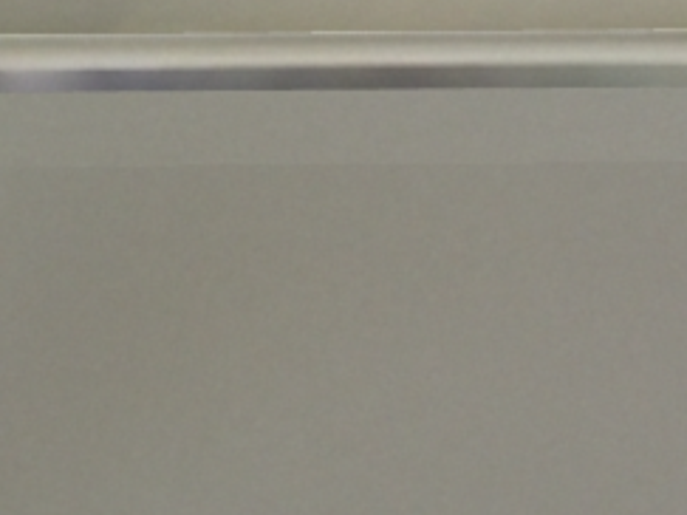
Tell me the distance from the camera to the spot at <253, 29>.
69.6 cm
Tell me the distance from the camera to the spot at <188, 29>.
69.7 cm
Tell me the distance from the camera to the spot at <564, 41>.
62.8 cm
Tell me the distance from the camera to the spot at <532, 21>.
69.4 cm
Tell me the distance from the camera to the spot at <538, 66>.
62.1 cm
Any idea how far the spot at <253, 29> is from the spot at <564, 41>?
9.5 cm
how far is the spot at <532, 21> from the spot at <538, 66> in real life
7.4 cm
